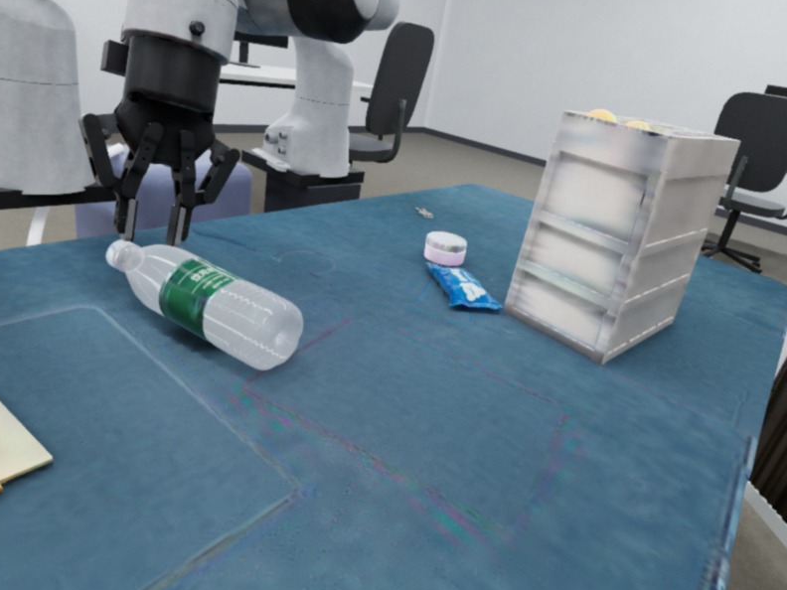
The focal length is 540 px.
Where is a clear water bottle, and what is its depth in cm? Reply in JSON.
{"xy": [258, 321], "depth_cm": 43.1}
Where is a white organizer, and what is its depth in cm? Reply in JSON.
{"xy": [659, 196], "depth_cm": 50.8}
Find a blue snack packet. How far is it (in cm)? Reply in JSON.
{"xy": [459, 279], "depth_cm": 68.5}
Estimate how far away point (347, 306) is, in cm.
60.3
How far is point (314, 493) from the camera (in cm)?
34.9
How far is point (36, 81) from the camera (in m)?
0.672
